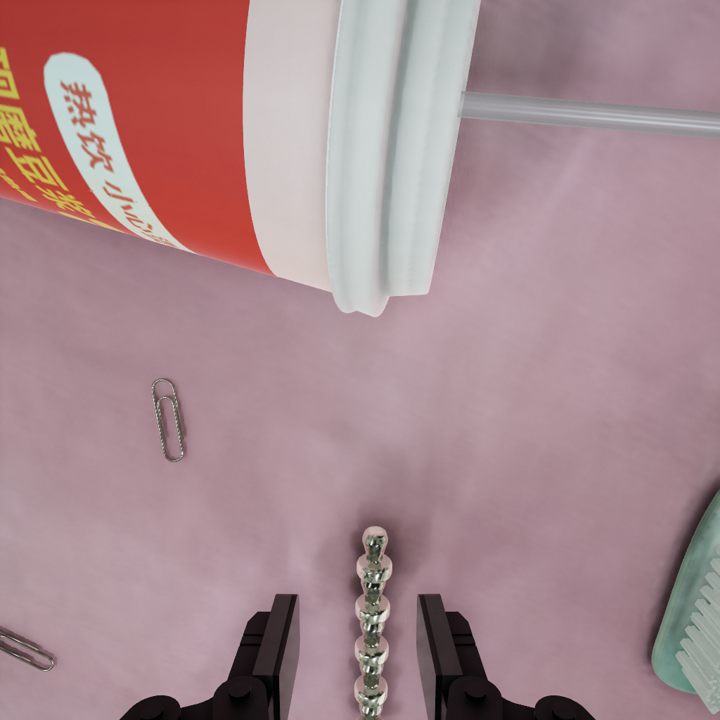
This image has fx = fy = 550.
What's the range from the camera to the beaded rod seen at (x=375, y=615)? Answer: about 17.8 centimetres
Are the camera and the silver paper clip seen at (x=32, y=648) separated by more than 8 centimetres? Answer: yes
Is the spot at pixel (x=197, y=194) nearer the camera than the spot at pixel (x=252, y=631) is? Answer: yes
Report the depth value at the spot at pixel (x=173, y=152). Answer: about 9.1 centimetres
From this vantage point, how far off is the spot at pixel (x=266, y=53)? Answer: about 8.0 centimetres
Find the distance between the spot at pixel (x=172, y=138) and the camera. Answer: about 9.0 centimetres
How far is the spot at pixel (x=192, y=179) from where the picture was taken? Answer: about 9.4 centimetres
What depth does the camera see the spot at pixel (x=225, y=67) at? Answer: about 8.2 centimetres
